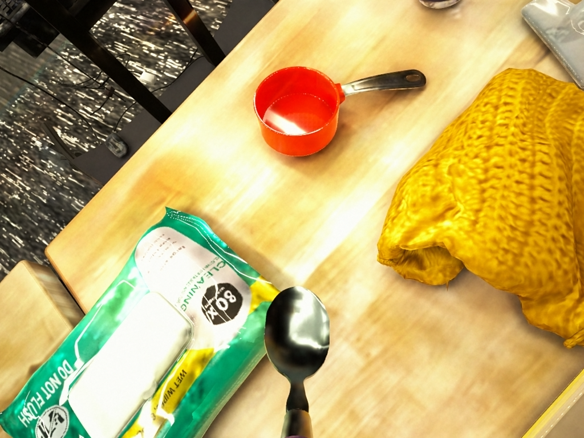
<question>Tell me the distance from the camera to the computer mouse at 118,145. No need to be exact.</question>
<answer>About 57 inches.</answer>
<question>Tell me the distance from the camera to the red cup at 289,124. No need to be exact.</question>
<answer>About 16 inches.</answer>
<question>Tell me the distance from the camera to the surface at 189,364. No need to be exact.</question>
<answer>About 13 inches.</answer>
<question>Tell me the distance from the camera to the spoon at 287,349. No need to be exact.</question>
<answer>About 8 inches.</answer>
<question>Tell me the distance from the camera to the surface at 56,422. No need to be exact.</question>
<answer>About 13 inches.</answer>
